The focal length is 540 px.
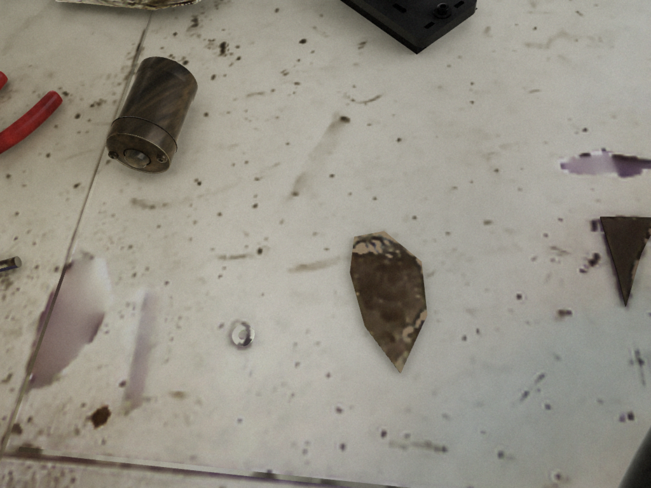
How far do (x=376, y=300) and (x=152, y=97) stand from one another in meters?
0.239

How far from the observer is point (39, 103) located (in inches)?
19.58

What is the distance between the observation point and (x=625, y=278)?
0.359 m

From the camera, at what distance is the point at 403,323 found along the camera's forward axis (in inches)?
14.38

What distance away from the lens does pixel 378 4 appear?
485 mm

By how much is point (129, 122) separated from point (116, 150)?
1.15 inches

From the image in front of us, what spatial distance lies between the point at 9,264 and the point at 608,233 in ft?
1.468

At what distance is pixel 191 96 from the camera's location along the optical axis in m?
0.466

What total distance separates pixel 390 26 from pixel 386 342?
0.937 feet

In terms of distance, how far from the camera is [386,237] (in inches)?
15.65

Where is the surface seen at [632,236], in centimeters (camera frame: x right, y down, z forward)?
(21.1, -0.5, 37.2)

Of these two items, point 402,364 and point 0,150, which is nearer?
point 402,364

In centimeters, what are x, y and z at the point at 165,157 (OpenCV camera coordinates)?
(-12.6, -6.8, 42.9)

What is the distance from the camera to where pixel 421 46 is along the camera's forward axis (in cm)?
46.6

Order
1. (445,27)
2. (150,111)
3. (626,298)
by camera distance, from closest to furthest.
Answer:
(626,298) → (150,111) → (445,27)

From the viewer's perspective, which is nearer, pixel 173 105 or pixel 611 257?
pixel 611 257

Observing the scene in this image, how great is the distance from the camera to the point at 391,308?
371mm

